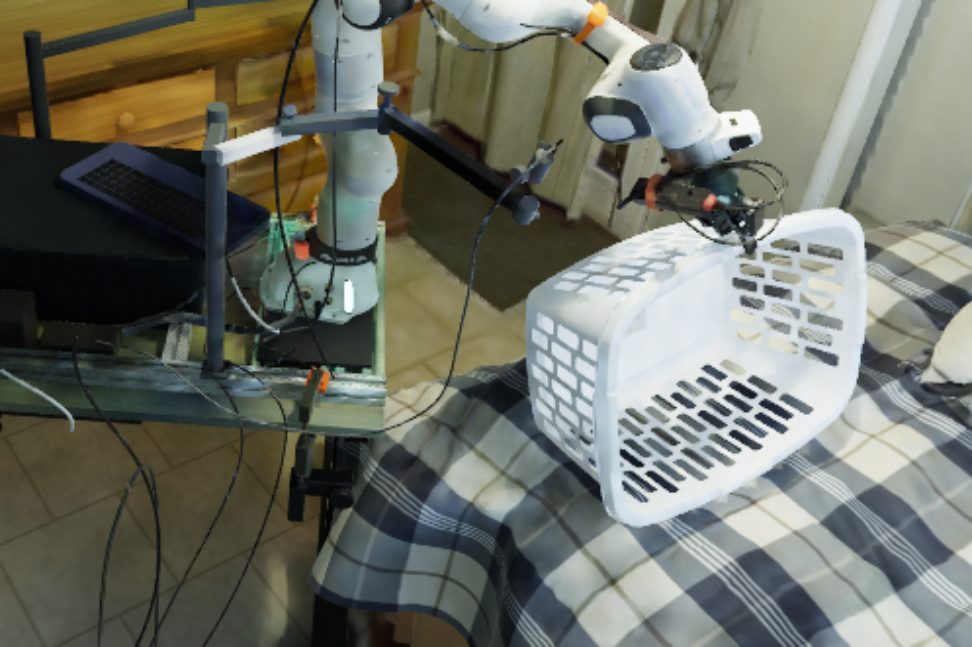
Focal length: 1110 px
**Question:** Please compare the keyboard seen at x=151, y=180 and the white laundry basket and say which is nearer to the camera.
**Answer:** the white laundry basket

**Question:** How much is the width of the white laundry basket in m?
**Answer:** 0.59m

